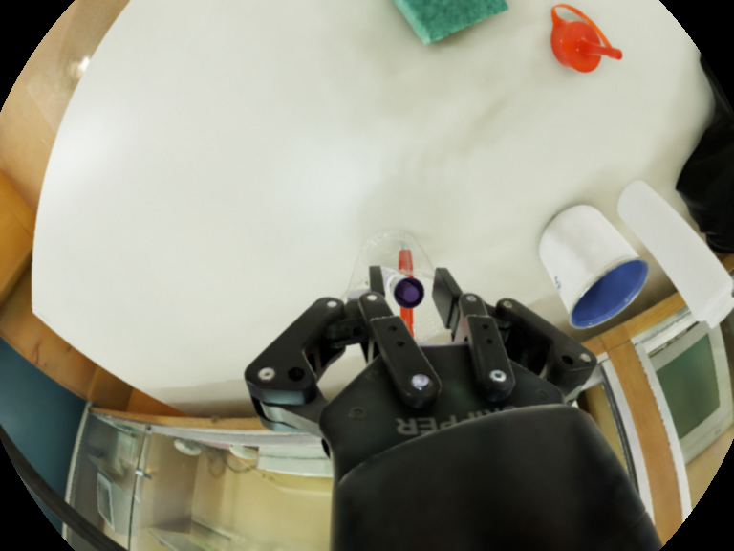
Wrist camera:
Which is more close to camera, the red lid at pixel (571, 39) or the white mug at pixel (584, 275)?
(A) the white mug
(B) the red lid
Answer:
(B) the red lid
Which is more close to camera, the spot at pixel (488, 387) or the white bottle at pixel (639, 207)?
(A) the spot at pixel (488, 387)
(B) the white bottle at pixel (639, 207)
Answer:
(A) the spot at pixel (488, 387)
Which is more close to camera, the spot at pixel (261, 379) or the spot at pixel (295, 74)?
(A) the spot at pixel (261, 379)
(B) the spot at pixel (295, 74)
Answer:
(A) the spot at pixel (261, 379)
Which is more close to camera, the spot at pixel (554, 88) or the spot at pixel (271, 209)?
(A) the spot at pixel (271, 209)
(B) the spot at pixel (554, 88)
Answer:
(B) the spot at pixel (554, 88)
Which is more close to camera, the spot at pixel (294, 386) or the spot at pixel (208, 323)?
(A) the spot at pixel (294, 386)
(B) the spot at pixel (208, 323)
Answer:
(A) the spot at pixel (294, 386)
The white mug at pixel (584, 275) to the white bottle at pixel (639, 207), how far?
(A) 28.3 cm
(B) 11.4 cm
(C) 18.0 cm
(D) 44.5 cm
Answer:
(B) 11.4 cm
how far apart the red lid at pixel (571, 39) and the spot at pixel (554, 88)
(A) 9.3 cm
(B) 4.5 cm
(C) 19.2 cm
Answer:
(B) 4.5 cm
